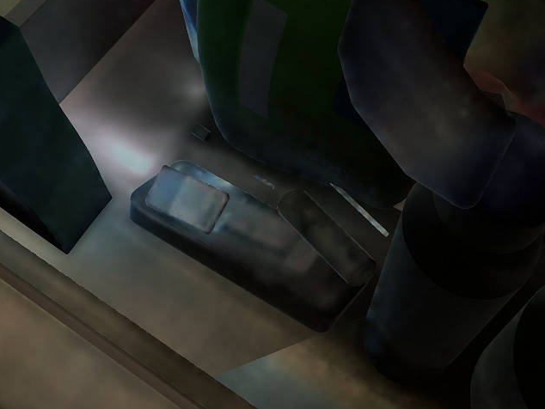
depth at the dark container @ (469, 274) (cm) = 27.5
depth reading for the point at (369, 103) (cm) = 23.3
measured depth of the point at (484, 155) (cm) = 21.8
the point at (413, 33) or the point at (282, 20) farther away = point at (282, 20)
